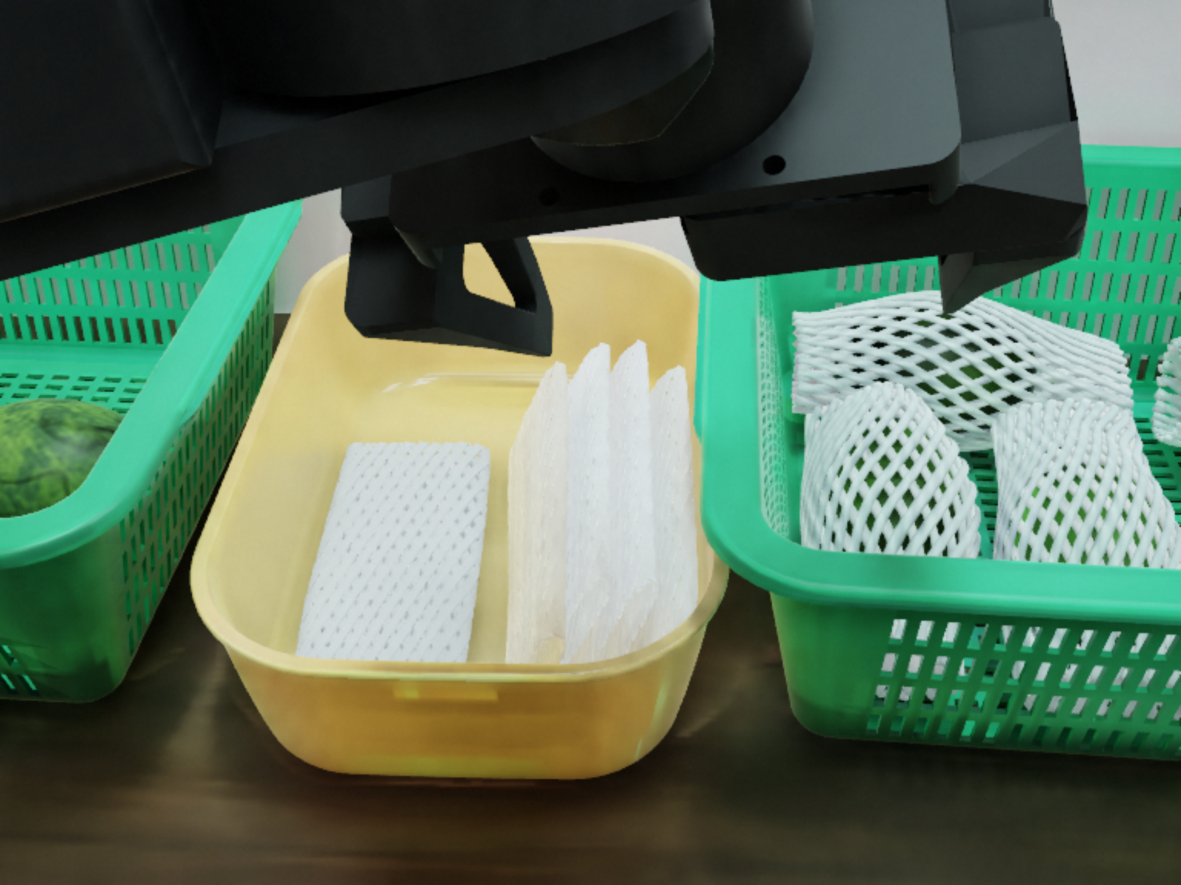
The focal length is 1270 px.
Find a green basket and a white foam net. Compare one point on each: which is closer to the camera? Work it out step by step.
Green basket: at (220, 349), depth ~ 41.0 cm
White foam net: at (428, 550), depth ~ 46.4 cm
Compare the depths: 41.0 < 46.4
Closer to the camera: green basket
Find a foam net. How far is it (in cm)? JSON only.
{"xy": [537, 461], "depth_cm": 45.0}
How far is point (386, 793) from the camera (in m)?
0.40
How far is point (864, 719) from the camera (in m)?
0.40
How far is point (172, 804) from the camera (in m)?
0.39
